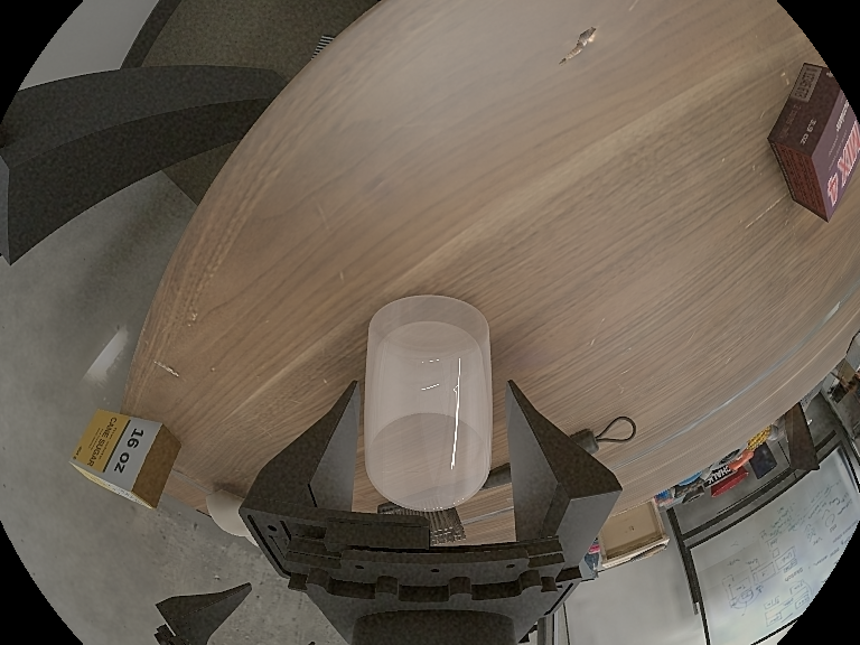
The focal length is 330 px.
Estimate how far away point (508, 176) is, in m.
0.136
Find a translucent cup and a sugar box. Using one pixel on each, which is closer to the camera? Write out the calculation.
Translucent cup: at (448, 361), depth ≈ 12.9 cm
Sugar box: at (149, 455), depth ≈ 24.3 cm
Depths: 12.9 < 24.3
Closer: translucent cup
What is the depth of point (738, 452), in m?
0.473
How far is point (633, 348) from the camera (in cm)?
20.5
